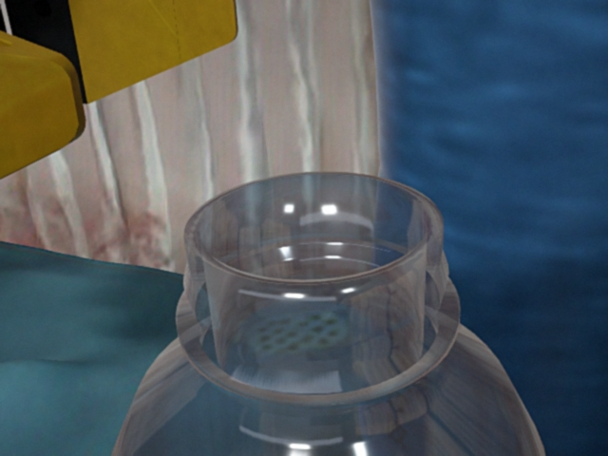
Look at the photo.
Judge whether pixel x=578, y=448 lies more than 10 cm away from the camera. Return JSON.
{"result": true}
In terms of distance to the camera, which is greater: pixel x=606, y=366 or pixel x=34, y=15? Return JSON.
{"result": "pixel x=34, y=15"}
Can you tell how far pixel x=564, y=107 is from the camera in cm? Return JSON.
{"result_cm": 10.9}
